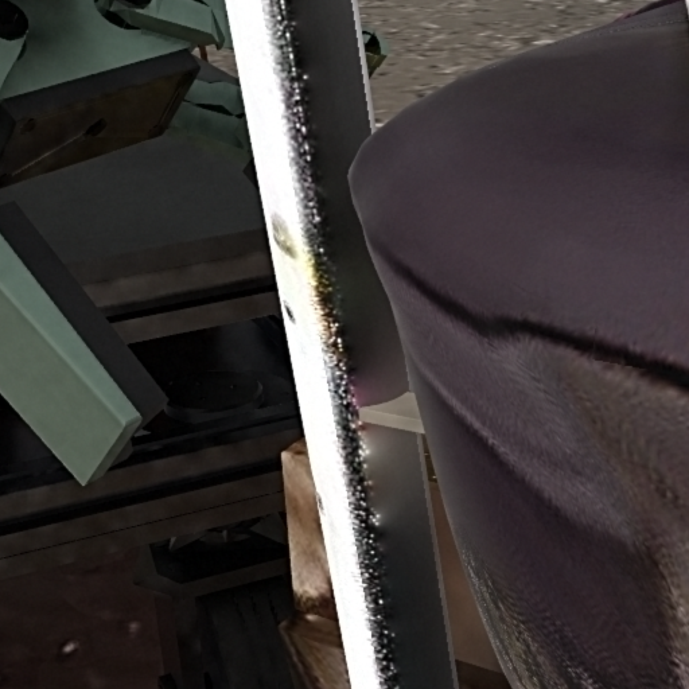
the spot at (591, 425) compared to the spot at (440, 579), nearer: The spot at (591, 425)
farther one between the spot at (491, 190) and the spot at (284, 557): The spot at (284, 557)
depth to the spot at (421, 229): 20 centimetres
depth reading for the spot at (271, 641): 76 centimetres
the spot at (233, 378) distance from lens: 77 centimetres
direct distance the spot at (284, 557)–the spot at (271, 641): 4 centimetres
